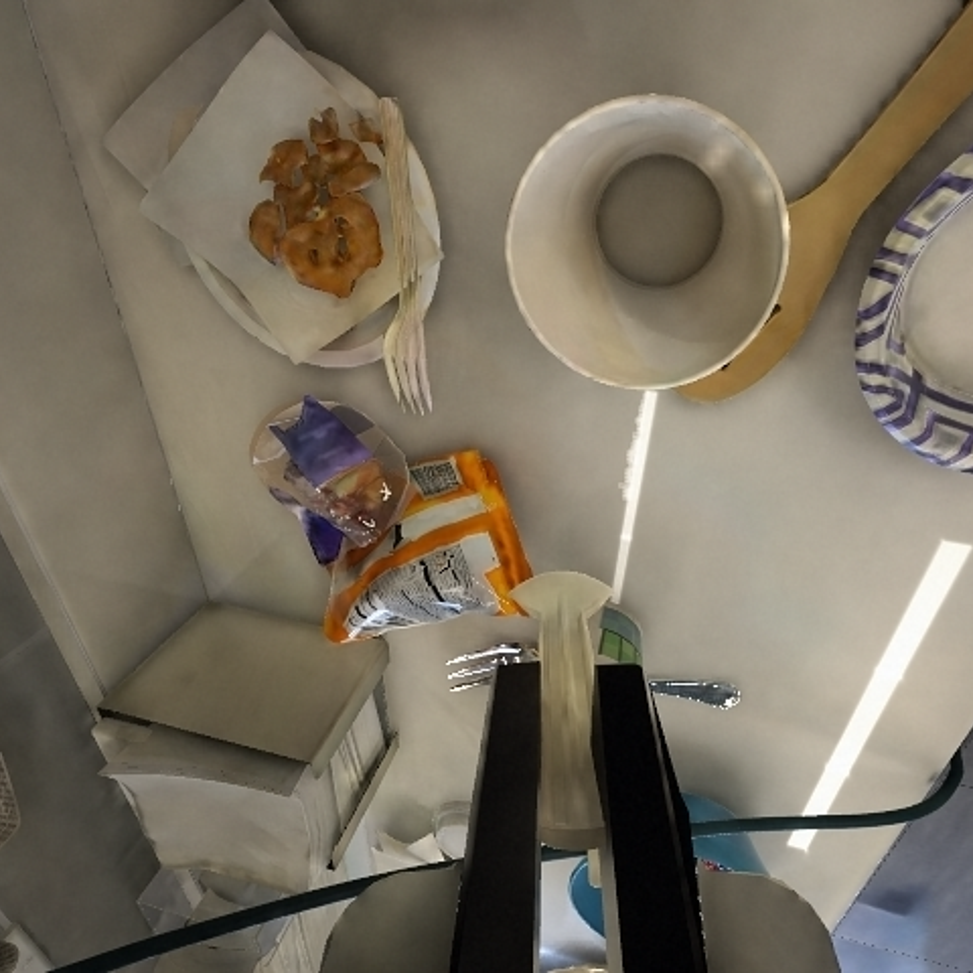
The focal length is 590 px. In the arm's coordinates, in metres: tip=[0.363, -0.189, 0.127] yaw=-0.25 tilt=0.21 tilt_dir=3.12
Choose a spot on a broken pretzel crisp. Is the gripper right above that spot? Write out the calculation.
Broken pretzel crisp: at (305, 199)
Going straight down, the gripper lands at: (652, 364)
Error right in the image: about -0.185 m
Error up in the image: about 0.047 m
Image right, in the arm's axes = (cos(yaw), sin(yaw)) = (cos(-0.25), sin(-0.25)) = (0.969, -0.247)
Image up, in the arm's axes = (-sin(yaw), cos(yaw)) = (0.247, 0.969)
Move = error right * image right + error up * image up = -0.185 * (0.969, -0.247) + 0.047 * (0.247, 0.969) = (-0.168, 0.091) m
Target = tip + move = (0.363, -0.189) + (-0.168, 0.091) = (0.195, -0.098) m
Distance to move = sqrt((-0.168)^2 + 0.091^2) = 0.191 m
Lined up (within 0.02 m)? 0.191 >= 0.02, so no
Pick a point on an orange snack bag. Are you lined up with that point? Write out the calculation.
Orange snack bag: at (471, 552)
Going straight down, the gripper lands at: (652, 364)
Error right in the image: about -0.098 m
Error up in the image: about -0.135 m
Image right, in the arm's axes = (cos(yaw), sin(yaw)) = (cos(-0.25), sin(-0.25)) = (0.969, -0.247)
Image up, in the arm's axes = (-sin(yaw), cos(yaw)) = (0.247, 0.969)
Move = error right * image right + error up * image up = -0.098 * (0.969, -0.247) + (-0.135) * (0.247, 0.969) = (-0.128, -0.107) m
Target = tip + move = (0.363, -0.189) + (-0.128, -0.107) = (0.235, -0.296) m
Distance to move = sqrt((-0.128)^2 + (-0.107)^2) = 0.167 m
Lined up (within 0.02 m)? 0.167 >= 0.02, so no
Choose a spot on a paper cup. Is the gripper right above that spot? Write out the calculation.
Paper cup: at (607, 177)
Going straight down, the gripper lands at: (652, 364)
Error right in the image: about -0.030 m
Error up in the image: about 0.057 m
Image right, in the arm's axes = (cos(yaw), sin(yaw)) = (cos(-0.25), sin(-0.25)) = (0.969, -0.247)
Image up, in the arm's axes = (-sin(yaw), cos(yaw)) = (0.247, 0.969)
Move = error right * image right + error up * image up = -0.030 * (0.969, -0.247) + 0.057 * (0.247, 0.969) = (-0.015, 0.063) m
Target = tip + move = (0.363, -0.189) + (-0.015, 0.063) = (0.348, -0.126) m
Distance to move = sqrt((-0.015)^2 + 0.063^2) = 0.065 m
Lined up (within 0.02 m)? 0.065 >= 0.02, so no
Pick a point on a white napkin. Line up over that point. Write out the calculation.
White napkin: at (219, 151)
Going straight down, the gripper lands at: (652, 364)
Error right in the image: about -0.215 m
Error up in the image: about 0.068 m
Image right, in the arm's axes = (cos(yaw), sin(yaw)) = (cos(-0.25), sin(-0.25)) = (0.969, -0.247)
Image up, in the arm's axes = (-sin(yaw), cos(yaw)) = (0.247, 0.969)
Move = error right * image right + error up * image up = -0.215 * (0.969, -0.247) + 0.068 * (0.247, 0.969) = (-0.192, 0.119) m
Target = tip + move = (0.363, -0.189) + (-0.192, 0.119) = (0.171, -0.070) m
Distance to move = sqrt((-0.192)^2 + 0.119^2) = 0.226 m
Lined up before moving (within 0.02 m)? 0.226 >= 0.02, so no
